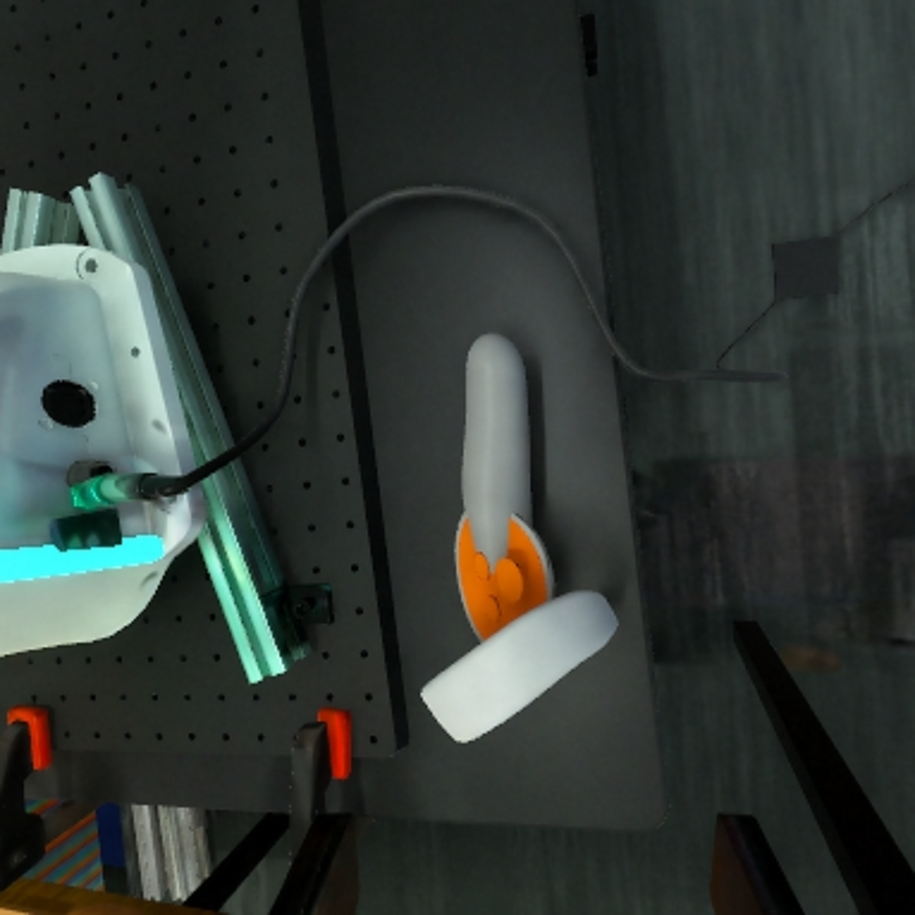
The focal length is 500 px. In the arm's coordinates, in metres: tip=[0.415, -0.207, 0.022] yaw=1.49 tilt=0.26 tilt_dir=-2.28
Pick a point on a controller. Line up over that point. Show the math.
Controller: pixel (522, 627)
Going straight down, the gripper lands at: (581, 625)
Offset right in the picture ≈ -0.022 m
Offset up in the picture ≈ 0.003 m
Picture right, in the arm's axes = (cos(yaw), sin(yaw)) = (cos(1.49), sin(1.49)) = (0.081, 0.997)
Picture up, in the arm's axes = (-sin(yaw), cos(yaw)) = (-0.997, 0.081)
Move = offset right × picture right + offset up × picture up = -0.022 × (0.081, 0.997) + 0.003 × (-0.997, 0.081) = (-0.005, -0.022) m
Goal = tip + move = (0.415, -0.207) + (-0.005, -0.022) = (0.410, -0.229) m
Length of the move = √((-0.005)² + (-0.022)²) = 0.023 m
Already lined up (within 0.02 m)? 0.023 ≥ 0.02, so no
